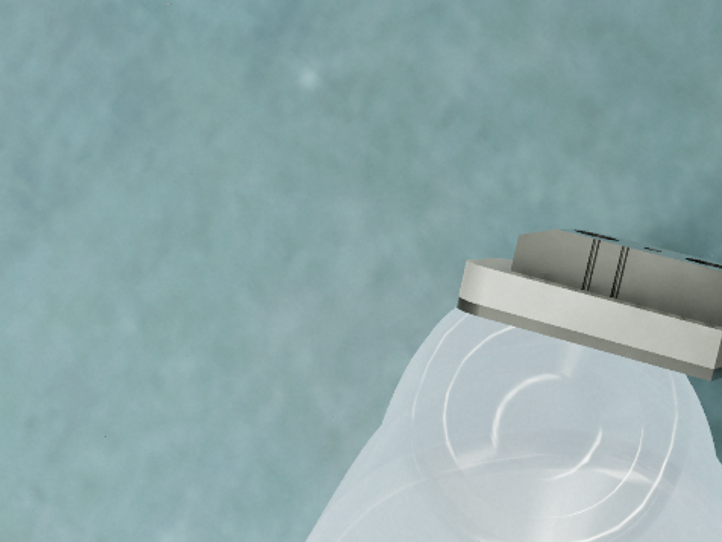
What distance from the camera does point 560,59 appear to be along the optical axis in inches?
11.75

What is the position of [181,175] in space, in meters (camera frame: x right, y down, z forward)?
(-0.032, -0.017, 0.306)

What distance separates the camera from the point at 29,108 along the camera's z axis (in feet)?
1.009

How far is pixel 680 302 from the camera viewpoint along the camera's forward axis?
21.7 centimetres

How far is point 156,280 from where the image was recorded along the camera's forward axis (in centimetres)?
30.8

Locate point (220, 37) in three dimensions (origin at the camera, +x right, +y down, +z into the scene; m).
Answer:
(-0.025, -0.041, 0.303)

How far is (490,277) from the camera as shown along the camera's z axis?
224mm

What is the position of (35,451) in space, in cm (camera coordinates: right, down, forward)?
(-6.0, 3.3, 31.3)

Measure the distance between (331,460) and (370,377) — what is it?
1.7cm

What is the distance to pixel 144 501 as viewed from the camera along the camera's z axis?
31.2 centimetres

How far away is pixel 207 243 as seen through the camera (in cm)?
30.7

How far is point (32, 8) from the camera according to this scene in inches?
12.04

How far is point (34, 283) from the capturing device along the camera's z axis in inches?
12.22
